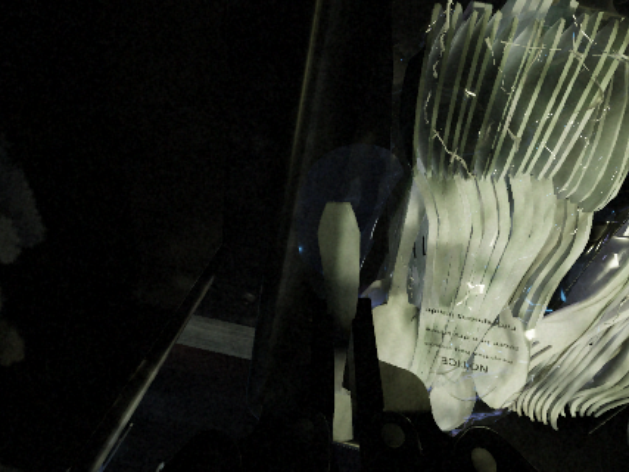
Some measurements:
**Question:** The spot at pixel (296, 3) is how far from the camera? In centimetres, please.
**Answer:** 14.3 cm

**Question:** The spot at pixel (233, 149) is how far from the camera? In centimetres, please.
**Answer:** 18.3 cm

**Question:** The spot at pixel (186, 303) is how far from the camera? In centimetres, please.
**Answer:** 17.4 cm

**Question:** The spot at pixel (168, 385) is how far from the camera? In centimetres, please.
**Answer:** 179.1 cm

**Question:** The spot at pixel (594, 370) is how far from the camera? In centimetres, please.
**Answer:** 16.8 cm

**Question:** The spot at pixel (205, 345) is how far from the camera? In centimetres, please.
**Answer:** 156.4 cm

